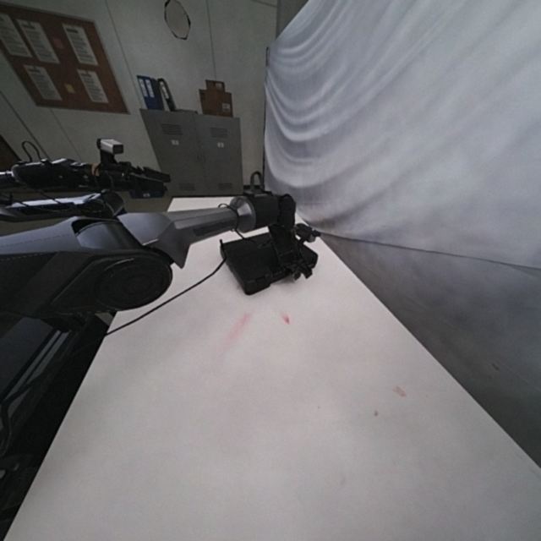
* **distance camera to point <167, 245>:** 154mm
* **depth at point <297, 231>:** 411mm
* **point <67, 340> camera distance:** 362mm
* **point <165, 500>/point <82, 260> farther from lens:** Point <165, 500>
